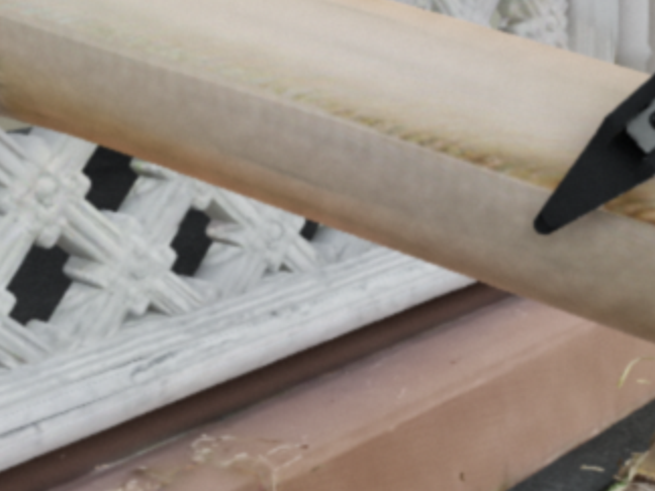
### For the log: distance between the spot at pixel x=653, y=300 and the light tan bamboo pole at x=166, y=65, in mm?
The distance of the spot at pixel x=653, y=300 from the light tan bamboo pole at x=166, y=65 is about 164 millimeters.

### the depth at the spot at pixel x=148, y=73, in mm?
From the lens, the spot at pixel x=148, y=73 is about 355 millimeters away.

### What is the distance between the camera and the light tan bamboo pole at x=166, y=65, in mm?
The camera's distance to the light tan bamboo pole at x=166, y=65 comes out to 352 millimeters.

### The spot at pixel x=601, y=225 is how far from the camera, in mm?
From the lens, the spot at pixel x=601, y=225 is about 311 millimeters away.

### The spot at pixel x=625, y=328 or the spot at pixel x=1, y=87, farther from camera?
Of the two, the spot at pixel x=625, y=328 and the spot at pixel x=1, y=87, the farther is the spot at pixel x=1, y=87.

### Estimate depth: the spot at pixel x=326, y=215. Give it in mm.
The spot at pixel x=326, y=215 lies at roughly 356 millimeters from the camera.

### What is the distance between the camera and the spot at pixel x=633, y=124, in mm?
The spot at pixel x=633, y=124 appears at a camera distance of 296 millimeters.

